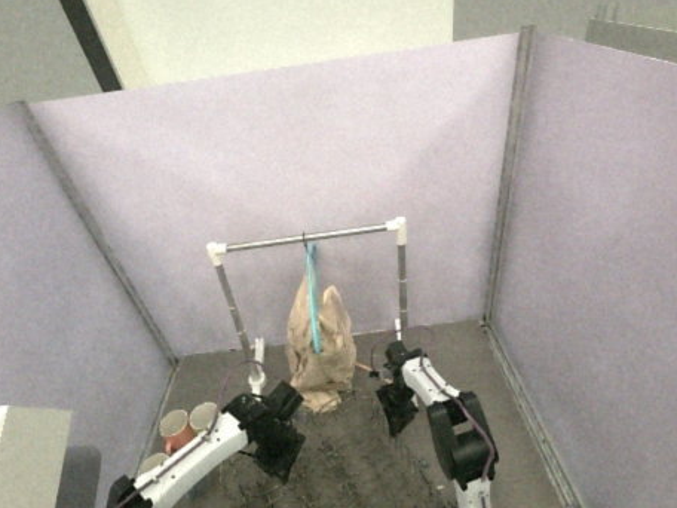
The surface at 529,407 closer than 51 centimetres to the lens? no
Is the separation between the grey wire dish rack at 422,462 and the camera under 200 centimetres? yes
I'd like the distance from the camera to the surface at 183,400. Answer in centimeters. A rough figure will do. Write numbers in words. one hundred thirty centimetres
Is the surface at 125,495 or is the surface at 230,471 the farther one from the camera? the surface at 230,471
